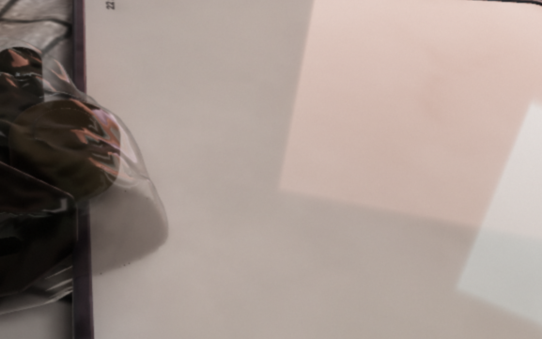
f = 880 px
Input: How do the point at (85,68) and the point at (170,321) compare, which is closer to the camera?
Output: The point at (170,321).
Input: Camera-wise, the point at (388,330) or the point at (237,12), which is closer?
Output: The point at (388,330).
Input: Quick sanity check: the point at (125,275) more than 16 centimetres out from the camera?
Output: Yes.
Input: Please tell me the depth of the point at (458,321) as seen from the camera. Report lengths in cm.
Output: 23.7 centimetres.
